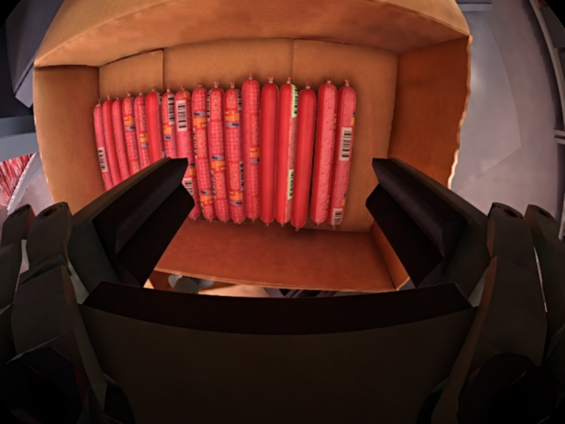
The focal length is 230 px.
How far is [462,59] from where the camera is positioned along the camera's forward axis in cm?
9.4

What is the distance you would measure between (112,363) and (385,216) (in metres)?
0.08

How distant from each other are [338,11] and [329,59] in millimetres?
77

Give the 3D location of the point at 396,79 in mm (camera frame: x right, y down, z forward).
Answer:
(109, -127, 180)

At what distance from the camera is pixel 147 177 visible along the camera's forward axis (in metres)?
0.07

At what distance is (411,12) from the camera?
8.1 centimetres

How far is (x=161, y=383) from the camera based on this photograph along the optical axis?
0.049 feet

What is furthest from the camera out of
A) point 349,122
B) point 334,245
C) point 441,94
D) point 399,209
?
point 334,245

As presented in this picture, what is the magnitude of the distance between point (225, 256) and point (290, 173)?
0.10 m

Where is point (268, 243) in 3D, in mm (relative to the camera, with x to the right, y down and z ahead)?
(-14, 32, 233)

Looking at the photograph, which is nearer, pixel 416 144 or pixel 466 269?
pixel 466 269

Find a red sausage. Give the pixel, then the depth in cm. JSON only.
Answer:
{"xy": [310, 101], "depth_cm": 18.4}

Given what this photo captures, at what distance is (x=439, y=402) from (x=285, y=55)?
23.5 cm

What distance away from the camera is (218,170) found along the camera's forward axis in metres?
0.22

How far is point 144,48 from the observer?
0.17 metres

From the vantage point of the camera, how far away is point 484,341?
0.041 feet

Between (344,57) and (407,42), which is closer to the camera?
(407,42)

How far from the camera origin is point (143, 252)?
0.187 ft
